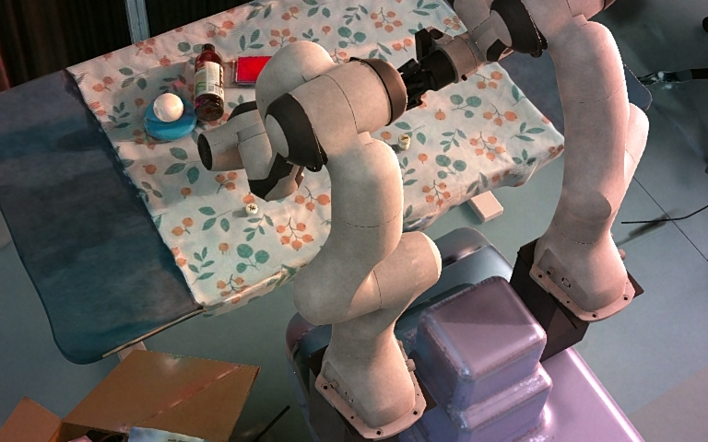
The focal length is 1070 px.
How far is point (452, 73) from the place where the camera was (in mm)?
2193

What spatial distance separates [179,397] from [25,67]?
2.822 ft

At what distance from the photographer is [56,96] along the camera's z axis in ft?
7.850

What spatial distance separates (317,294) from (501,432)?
28.73 inches

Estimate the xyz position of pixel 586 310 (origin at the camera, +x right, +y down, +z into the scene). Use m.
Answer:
(0.462, 0.178, 2.126)

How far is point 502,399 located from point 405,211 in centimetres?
43.6

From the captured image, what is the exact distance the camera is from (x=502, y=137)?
7.795 feet

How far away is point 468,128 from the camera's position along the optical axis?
2.387 metres

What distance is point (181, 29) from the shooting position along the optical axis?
251.0 centimetres

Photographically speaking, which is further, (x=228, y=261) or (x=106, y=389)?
(x=106, y=389)

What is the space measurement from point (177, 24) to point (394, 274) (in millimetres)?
1335

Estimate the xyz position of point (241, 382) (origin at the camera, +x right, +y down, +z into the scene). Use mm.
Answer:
(-250, 362, 2394)

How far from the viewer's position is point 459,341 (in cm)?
207.1

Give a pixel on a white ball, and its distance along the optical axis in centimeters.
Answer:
(164, 107), 230.3 centimeters

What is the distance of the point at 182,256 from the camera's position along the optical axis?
217.4 cm

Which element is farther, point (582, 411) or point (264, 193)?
point (582, 411)

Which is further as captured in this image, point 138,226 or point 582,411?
point 582,411

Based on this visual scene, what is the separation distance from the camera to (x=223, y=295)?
2.128 meters

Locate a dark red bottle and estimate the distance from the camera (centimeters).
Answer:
[206,67], 237.2 centimeters
